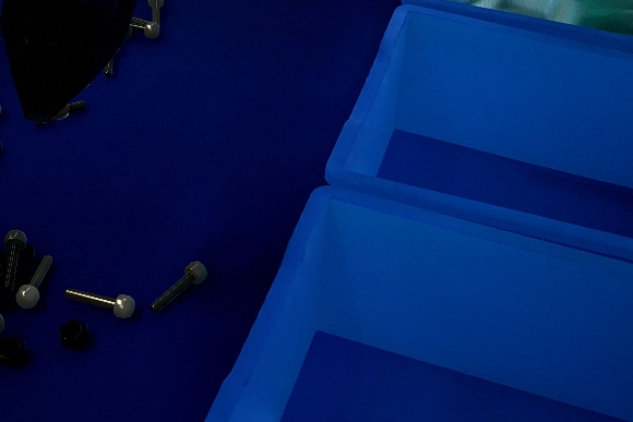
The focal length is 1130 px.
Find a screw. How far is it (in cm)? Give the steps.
Location: (119, 304)
Edges: (64, 294), (134, 308)
Apparent span = sqrt((134 - 64)^2 + (308 - 294)^2) = 71 px
Physical span: about 2.1 cm
Depth = focal length * physical span / apparent span = 1130 * 2.1 / 71 = 33.4 cm
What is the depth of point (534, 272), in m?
0.272
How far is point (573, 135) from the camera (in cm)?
35.9
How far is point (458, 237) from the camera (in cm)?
27.4
